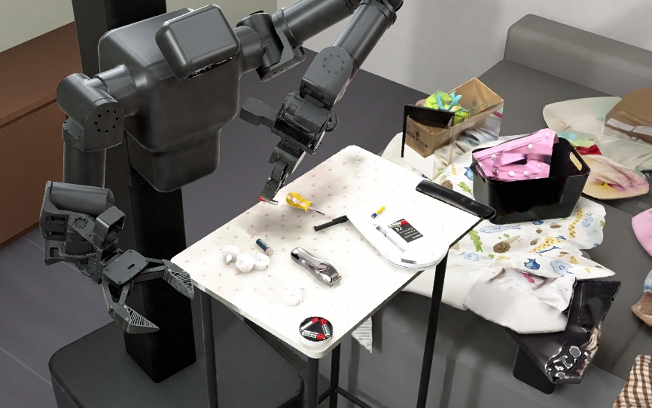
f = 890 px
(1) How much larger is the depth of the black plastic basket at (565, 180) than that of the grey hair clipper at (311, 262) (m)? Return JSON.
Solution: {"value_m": 0.7}
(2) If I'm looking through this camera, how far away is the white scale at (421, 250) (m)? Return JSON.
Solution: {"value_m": 1.9}
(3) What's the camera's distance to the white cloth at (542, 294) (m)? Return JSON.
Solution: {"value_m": 2.3}
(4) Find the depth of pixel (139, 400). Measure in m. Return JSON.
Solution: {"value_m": 2.6}
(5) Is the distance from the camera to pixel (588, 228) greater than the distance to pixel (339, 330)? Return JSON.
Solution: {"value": true}
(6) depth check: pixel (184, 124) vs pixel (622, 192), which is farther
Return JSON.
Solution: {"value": "pixel (622, 192)"}
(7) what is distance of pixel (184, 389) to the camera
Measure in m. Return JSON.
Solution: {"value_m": 2.6}
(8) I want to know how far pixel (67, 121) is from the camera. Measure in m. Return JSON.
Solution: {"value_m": 1.8}
